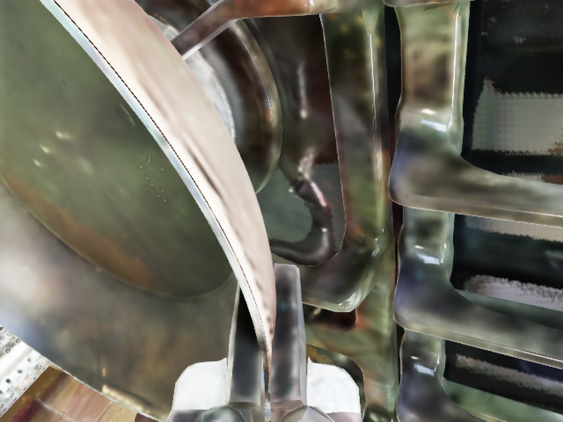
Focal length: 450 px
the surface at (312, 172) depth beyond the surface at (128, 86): 0.13 m
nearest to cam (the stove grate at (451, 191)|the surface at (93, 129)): The stove grate at (451, 191)
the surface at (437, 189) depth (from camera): 0.11 m
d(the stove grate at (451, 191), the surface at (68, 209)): 0.15 m
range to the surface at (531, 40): 0.13 m
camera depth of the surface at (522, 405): 0.21 m
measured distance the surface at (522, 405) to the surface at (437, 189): 0.15 m
